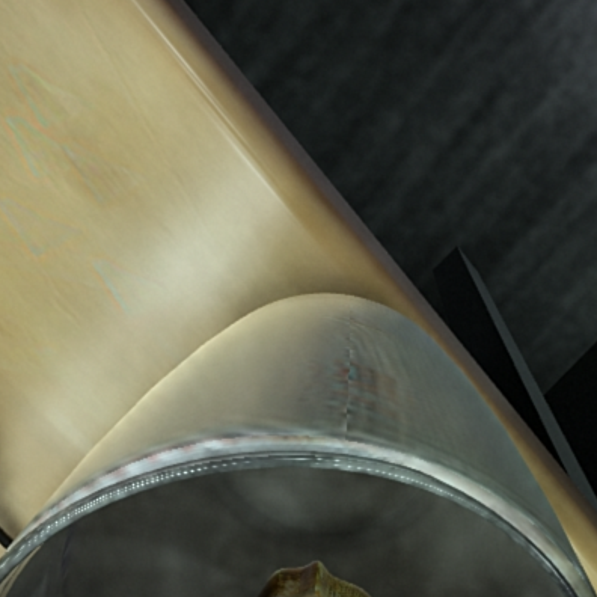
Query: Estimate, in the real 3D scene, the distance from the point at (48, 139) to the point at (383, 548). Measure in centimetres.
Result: 13.9
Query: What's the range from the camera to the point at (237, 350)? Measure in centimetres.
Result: 15.4
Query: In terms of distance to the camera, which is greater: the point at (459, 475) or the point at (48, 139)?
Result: point at (48, 139)
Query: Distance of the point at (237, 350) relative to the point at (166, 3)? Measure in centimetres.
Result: 10.5
